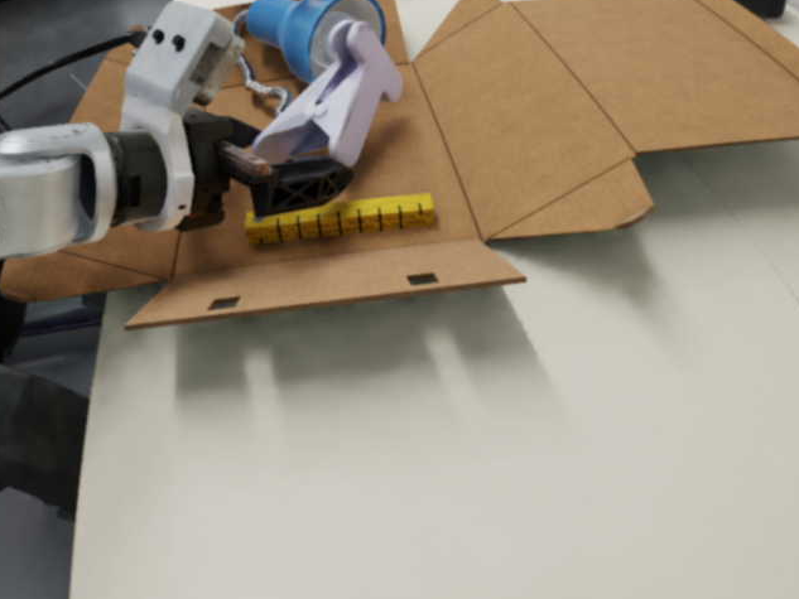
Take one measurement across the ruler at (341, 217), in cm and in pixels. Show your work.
True size ≈ 11.2 cm
Edge pixels: (244, 228), (434, 208)
Size in pixels = sqrt((434 - 244)^2 + (228 - 208)^2) = 191 px
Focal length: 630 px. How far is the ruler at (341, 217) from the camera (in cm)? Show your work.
Distance = focal length * true size / size in pixels = 630 * 11.2 / 191 = 36.9 cm
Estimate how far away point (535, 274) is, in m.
0.334
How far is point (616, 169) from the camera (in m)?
0.312
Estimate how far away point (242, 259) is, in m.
0.371
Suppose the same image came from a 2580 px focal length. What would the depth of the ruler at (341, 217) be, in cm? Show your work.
Distance = focal length * true size / size in pixels = 2580 * 11.2 / 191 = 151.3 cm
